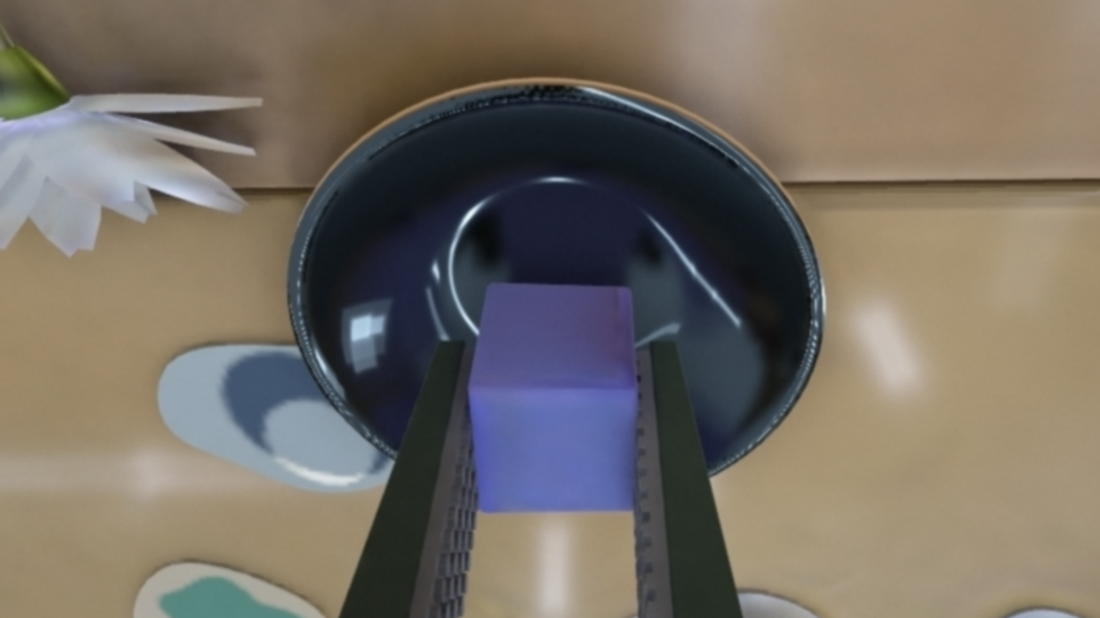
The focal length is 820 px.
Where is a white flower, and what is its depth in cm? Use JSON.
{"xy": [59, 183], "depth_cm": 13.2}
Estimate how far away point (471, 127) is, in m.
0.14
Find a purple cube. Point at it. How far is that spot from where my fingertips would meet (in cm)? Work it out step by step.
Where the fingertips would meet: at (558, 401), depth ≈ 14.9 cm
Purple cube: at (534, 352), depth ≈ 13.5 cm
Ahead = object depth − fingertip depth = 13.5 − 14.9 = -1.4 cm
Right of the fingertips ≈ -0.3 cm
Down from the fingertips ≈ -1.0 cm
Total distance = √(ahead² + right² + down²) = √((-1.4)² + (-0.3)² + (-1.0)²) = 1.7 cm
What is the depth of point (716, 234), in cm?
15.9
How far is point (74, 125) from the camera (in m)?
0.14
